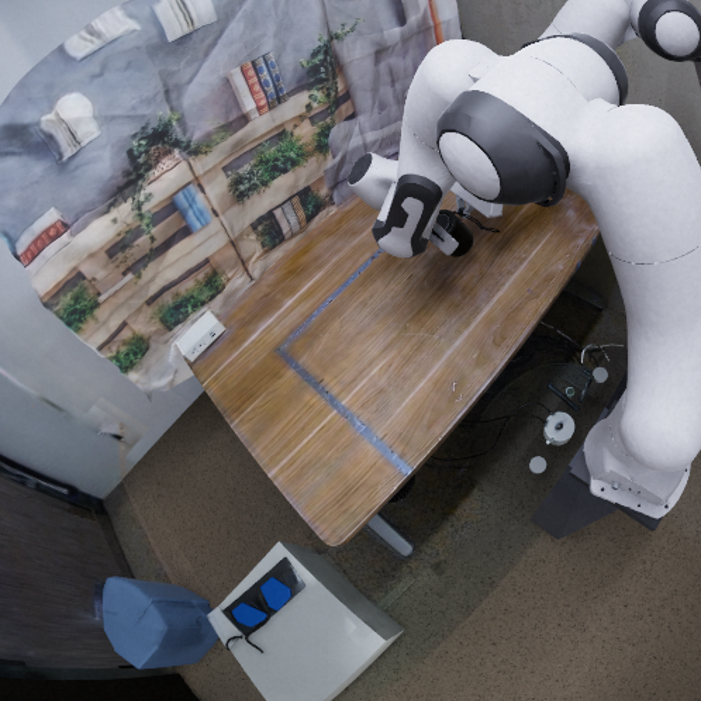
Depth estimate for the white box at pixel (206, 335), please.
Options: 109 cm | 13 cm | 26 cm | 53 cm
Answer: 109 cm
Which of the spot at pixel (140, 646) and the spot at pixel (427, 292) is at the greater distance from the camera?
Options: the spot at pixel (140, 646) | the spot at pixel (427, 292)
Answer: the spot at pixel (140, 646)
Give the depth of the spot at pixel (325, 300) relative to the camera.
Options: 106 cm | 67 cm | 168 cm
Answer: 106 cm
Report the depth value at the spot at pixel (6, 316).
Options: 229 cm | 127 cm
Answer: 127 cm
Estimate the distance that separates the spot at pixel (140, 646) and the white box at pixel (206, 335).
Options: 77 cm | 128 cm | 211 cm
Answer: 128 cm
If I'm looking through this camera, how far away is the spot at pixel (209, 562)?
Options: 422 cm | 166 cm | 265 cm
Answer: 166 cm
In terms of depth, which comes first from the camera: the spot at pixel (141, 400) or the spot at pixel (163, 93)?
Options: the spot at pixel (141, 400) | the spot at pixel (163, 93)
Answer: the spot at pixel (163, 93)
